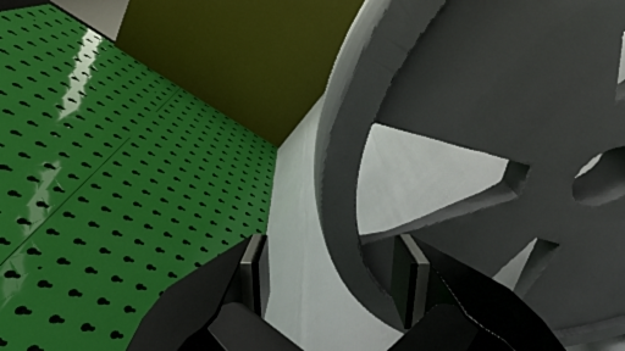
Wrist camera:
By how much does the camera's distance to the spot at pixel <159, 282> exceed its distance to the spot at pixel <535, 200>? Answer in a sentence.
Depth difference is 479 mm.
What is the depth value of the spot at pixel <264, 95>? Tell me briefly.
Approximately 1208 mm.
For my depth test, please say which of the spot at pixel <177, 66> and the spot at pixel <571, 221> is the farther object. Answer in a sentence.
That would be the spot at pixel <177, 66>.
For this image, is the spot at pixel <267, 146> less than 700 mm away from the camera?
no
What depth would a depth sensor at the camera report for the spot at pixel <621, 341>? Answer in a sentence.
That's 213 mm.
